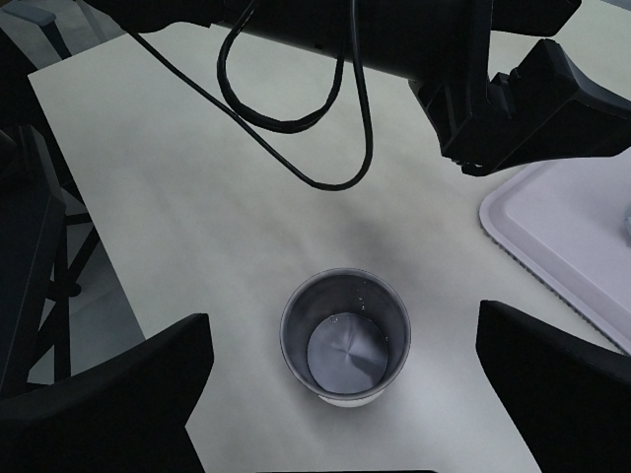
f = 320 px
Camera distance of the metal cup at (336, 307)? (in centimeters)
Seen from the camera, the metal cup at (336, 307) lies at a depth of 24.0 cm.
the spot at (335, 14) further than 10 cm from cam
Yes
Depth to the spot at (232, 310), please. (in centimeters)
The camera is separated from the spot at (232, 310) by 26.8 cm.
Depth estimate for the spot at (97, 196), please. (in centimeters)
The estimated depth of the spot at (97, 196) from the camera is 34.7 cm.
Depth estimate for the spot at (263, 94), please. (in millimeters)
From the viewpoint of this photo, the spot at (263, 94) is 404 mm away.
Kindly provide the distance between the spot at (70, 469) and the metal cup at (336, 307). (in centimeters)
Taking depth into account, the spot at (70, 469) and the metal cup at (336, 307) are 18.9 cm apart.
